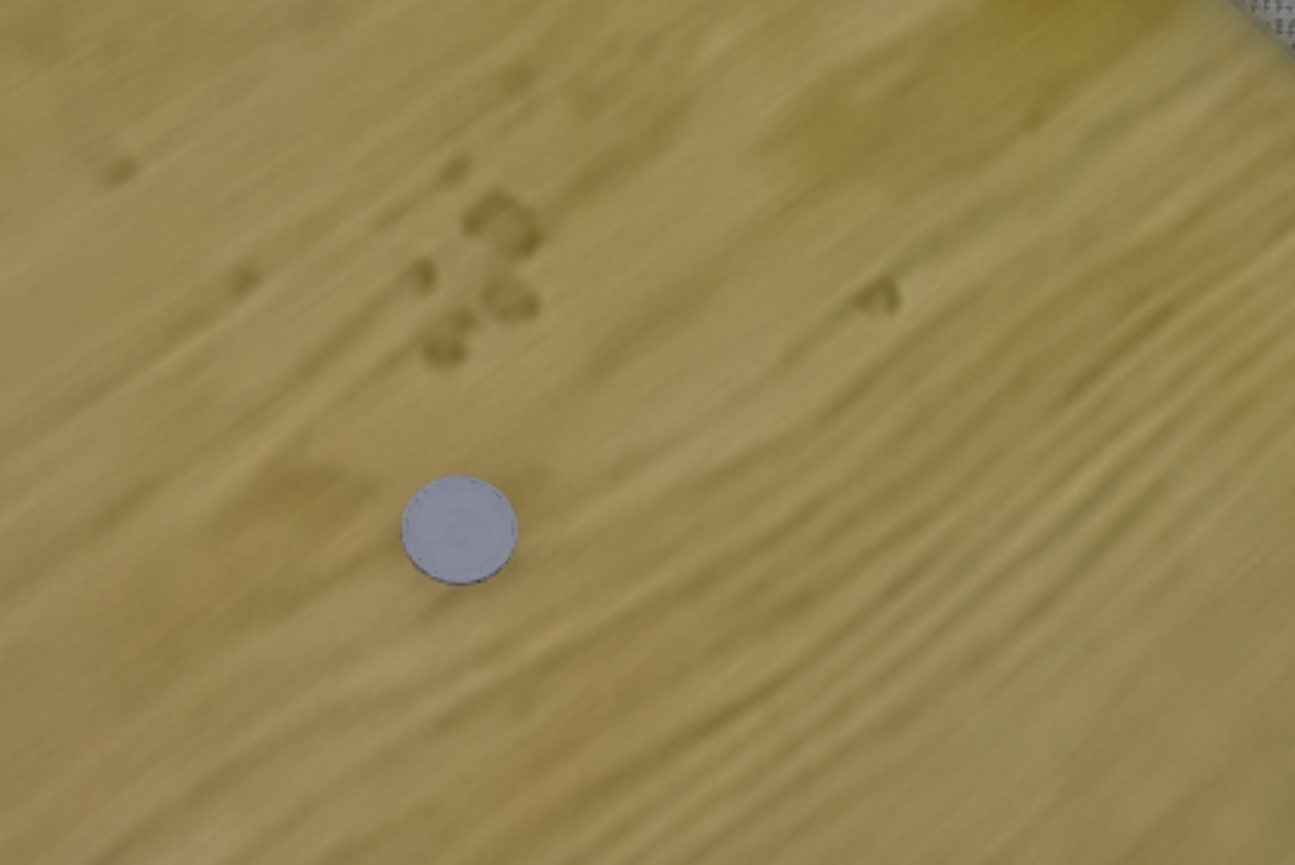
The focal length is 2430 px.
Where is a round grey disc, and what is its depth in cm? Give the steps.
Location: (435, 534)
Edges: (400, 530), (517, 530)
Apparent size = 517 - 400 = 117 px
True size ≈ 2.0 cm
Depth = focal length × true size / apparent size = 2430 × 2.0 / 117 = 41.5 cm
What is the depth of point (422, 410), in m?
0.424
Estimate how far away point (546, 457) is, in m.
0.424
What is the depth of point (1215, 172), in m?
0.486
